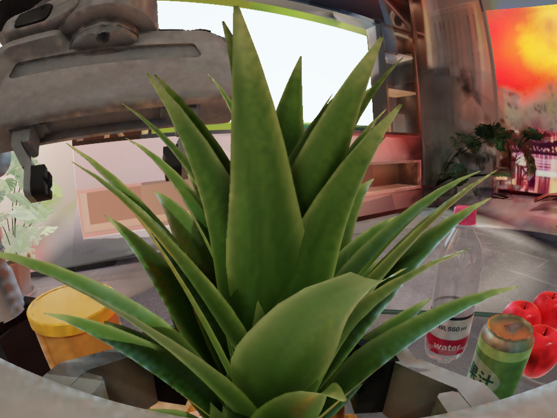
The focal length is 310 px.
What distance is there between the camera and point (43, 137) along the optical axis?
166mm

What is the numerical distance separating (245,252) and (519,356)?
0.329m

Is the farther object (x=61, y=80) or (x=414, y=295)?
(x=414, y=295)

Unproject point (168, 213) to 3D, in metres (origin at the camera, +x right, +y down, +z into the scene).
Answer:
(-0.034, 0.001, 0.092)

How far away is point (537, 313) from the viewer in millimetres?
318

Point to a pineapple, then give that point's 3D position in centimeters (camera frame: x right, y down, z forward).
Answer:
[270, 357], at (-0.1, 2.2, 4.1)

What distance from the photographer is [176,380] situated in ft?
0.206

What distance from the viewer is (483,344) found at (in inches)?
9.86

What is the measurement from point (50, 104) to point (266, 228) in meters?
0.187

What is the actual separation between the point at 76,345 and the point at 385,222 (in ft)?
0.633

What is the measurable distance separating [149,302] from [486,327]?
1.468 meters

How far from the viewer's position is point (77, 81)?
0.159 m

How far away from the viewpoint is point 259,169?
0.122 ft

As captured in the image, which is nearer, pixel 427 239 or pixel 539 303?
pixel 427 239

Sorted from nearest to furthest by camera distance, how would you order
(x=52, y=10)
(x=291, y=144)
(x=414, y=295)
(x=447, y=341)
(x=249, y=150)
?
(x=249, y=150) → (x=291, y=144) → (x=52, y=10) → (x=447, y=341) → (x=414, y=295)

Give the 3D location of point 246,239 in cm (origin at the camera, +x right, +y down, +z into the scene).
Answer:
(-0.5, 0.5, 4.6)

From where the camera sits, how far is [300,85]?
0.177 feet

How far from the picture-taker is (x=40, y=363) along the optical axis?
0.490m
